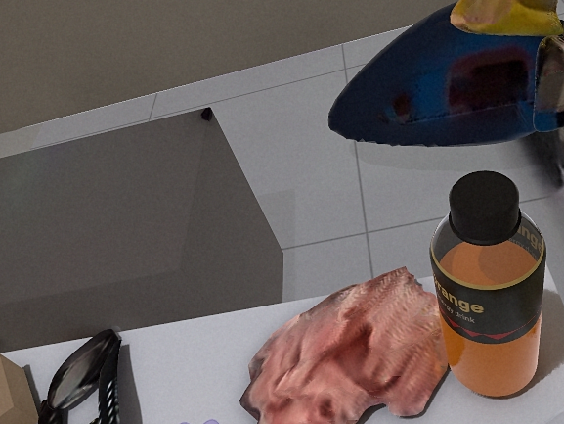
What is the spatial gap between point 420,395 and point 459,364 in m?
0.039

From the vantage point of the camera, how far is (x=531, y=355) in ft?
0.982

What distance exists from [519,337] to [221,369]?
229 mm

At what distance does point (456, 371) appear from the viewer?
0.331 metres

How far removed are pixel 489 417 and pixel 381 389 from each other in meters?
0.069

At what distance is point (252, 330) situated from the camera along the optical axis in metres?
0.427

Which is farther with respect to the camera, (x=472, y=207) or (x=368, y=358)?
(x=368, y=358)

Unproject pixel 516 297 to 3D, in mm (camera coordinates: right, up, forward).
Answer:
(113, -41, 246)

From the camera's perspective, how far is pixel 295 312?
0.425 metres

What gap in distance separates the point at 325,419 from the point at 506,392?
0.117 metres

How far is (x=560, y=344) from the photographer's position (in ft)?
1.122

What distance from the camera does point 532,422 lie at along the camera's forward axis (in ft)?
1.039

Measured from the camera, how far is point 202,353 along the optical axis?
42.8cm

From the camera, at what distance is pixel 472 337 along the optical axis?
279mm

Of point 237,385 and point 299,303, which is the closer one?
point 237,385

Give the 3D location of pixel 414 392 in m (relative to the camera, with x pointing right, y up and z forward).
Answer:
(0.087, -0.118, 0.340)

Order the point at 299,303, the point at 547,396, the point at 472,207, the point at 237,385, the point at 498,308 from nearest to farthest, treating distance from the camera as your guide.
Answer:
the point at 472,207 < the point at 498,308 < the point at 547,396 < the point at 237,385 < the point at 299,303
